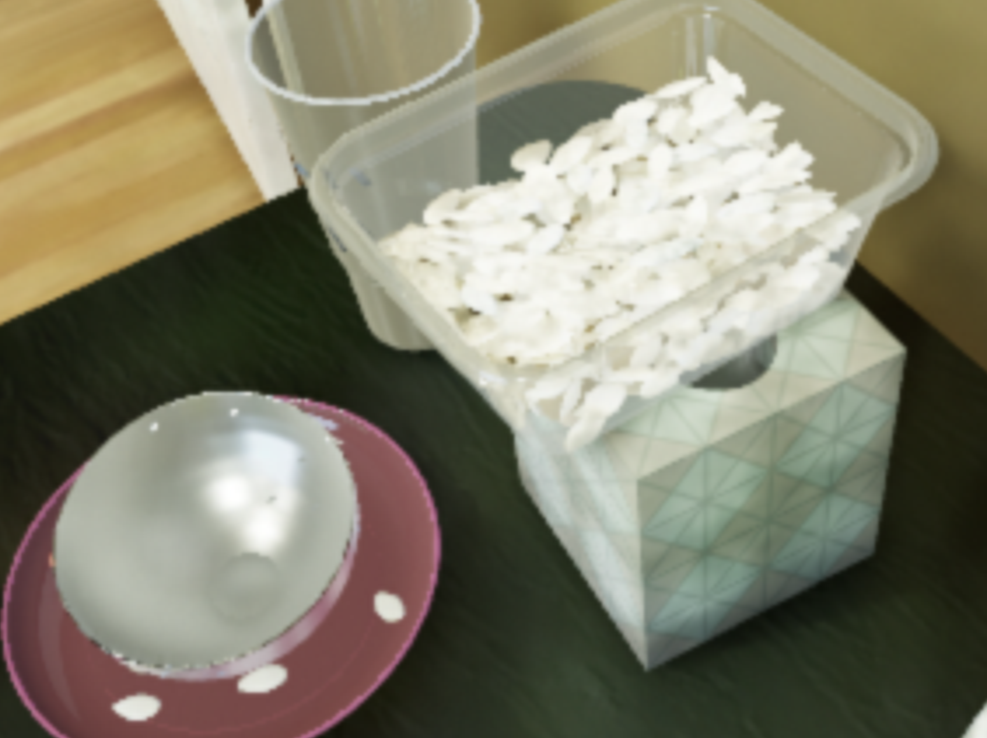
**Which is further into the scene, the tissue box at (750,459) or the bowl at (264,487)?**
the bowl

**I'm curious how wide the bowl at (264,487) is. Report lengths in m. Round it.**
0.12 meters

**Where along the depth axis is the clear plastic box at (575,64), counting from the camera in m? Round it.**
0.53 meters

